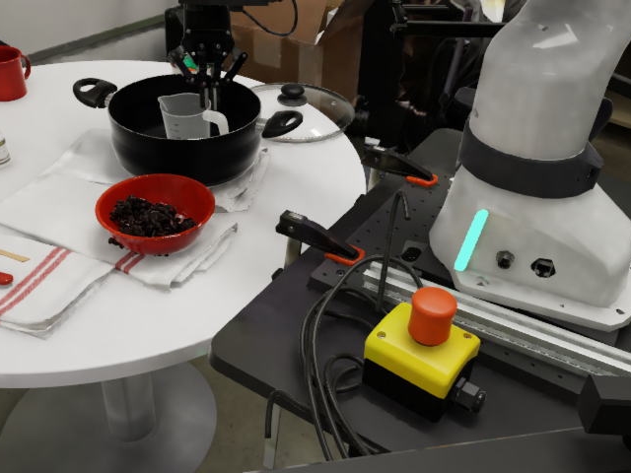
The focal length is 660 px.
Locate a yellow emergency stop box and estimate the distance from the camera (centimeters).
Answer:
[442, 385], 54.0 centimeters

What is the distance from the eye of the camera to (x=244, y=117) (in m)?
1.154

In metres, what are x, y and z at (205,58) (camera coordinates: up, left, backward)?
(0.279, 0.173, -1.031)

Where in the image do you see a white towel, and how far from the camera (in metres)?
(39,315), 0.779 metres

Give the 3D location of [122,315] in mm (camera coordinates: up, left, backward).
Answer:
(-98, 238, -809)

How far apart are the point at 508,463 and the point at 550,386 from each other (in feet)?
1.577

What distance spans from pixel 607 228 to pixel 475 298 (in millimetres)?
139

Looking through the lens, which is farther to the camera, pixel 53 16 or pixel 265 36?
pixel 53 16

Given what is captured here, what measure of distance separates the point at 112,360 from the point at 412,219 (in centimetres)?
39.0

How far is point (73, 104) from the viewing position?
49.55 inches

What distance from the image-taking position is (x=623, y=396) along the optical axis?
150mm

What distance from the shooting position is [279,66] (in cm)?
156.3

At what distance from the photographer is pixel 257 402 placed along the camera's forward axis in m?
1.585

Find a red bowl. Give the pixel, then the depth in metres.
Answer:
(190, 197), 0.960 metres

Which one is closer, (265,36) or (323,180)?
(323,180)

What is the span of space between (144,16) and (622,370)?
1894 mm

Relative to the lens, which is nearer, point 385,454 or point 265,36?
point 385,454

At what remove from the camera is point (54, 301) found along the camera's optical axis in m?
0.806

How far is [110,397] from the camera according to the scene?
137.2 centimetres

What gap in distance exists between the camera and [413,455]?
156 mm
